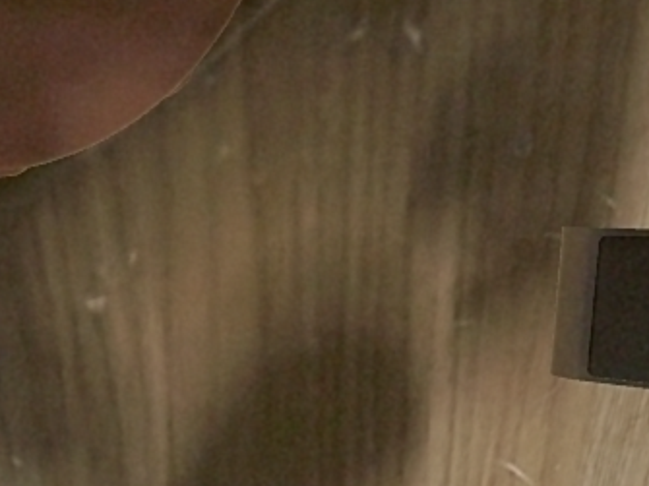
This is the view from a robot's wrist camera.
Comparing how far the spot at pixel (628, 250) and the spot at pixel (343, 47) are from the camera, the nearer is the spot at pixel (628, 250).
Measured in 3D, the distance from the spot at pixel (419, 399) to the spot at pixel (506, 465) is 4.4 cm.
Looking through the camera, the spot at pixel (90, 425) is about 17.5 cm away.
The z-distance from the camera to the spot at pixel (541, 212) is 22.1 cm.
